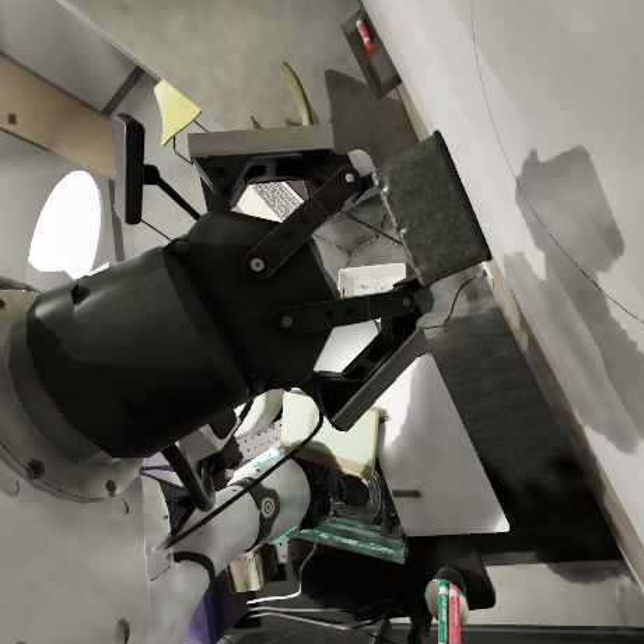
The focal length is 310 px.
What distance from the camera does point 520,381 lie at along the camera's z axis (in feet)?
4.445

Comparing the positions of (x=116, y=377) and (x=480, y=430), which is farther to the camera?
(x=480, y=430)

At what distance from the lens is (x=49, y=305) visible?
101 millimetres

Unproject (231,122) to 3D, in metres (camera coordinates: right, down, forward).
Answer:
(-0.347, -0.774, 1.175)

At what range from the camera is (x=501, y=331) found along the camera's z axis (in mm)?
1409

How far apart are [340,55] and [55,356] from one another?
1.350 meters

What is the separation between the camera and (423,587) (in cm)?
59.8

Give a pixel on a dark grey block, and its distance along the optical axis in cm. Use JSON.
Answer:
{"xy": [433, 237], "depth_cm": 11.1}

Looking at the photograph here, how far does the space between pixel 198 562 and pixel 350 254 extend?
1.642m

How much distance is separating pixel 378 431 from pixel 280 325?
57.5 cm

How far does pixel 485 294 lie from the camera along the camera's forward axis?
1460 millimetres

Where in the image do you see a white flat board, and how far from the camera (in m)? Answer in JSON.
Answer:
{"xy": [441, 454], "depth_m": 0.550}

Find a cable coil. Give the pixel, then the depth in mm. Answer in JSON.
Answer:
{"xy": [359, 514], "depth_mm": 649}

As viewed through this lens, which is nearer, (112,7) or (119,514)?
(119,514)

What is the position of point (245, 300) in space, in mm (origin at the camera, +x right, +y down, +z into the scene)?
(-31, -9, 129)

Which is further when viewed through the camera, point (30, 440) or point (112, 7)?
point (112, 7)

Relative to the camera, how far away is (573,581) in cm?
120.5

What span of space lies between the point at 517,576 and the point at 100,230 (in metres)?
2.274

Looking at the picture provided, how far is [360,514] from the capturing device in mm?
655

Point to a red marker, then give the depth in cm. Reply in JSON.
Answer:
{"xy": [455, 594], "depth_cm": 53.3}

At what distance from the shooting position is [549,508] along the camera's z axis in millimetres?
1264
